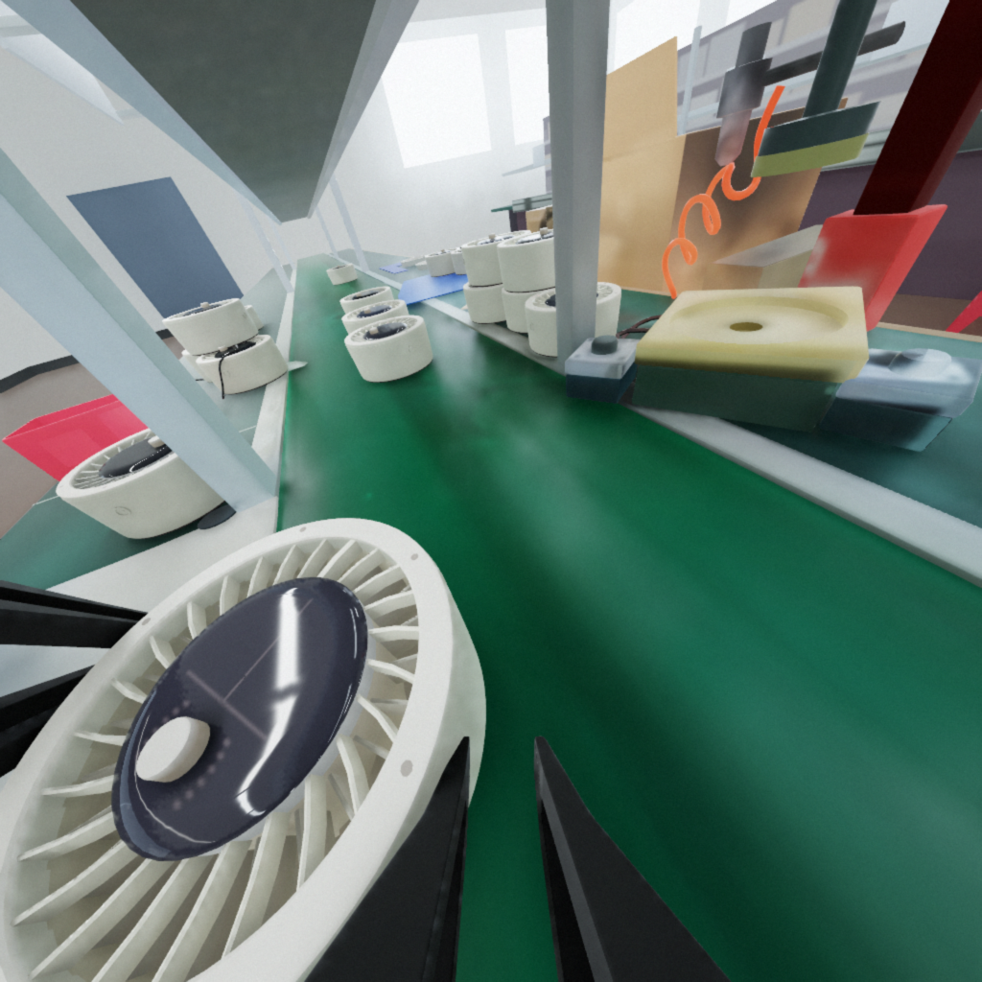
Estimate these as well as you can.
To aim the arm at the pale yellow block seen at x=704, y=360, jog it 0.196 m to the right and 0.176 m up.
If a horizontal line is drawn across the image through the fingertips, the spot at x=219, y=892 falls below it.
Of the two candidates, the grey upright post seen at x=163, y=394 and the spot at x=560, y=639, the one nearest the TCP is the spot at x=560, y=639.
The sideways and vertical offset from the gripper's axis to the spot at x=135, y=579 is 0.332 m to the left and 0.025 m down.
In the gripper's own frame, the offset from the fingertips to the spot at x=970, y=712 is 0.211 m to the right, 0.018 m down and 0.034 m forward.
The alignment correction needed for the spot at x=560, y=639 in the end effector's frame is 0.039 m to the right and 0.019 m down.
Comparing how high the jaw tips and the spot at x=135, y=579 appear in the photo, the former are lower.
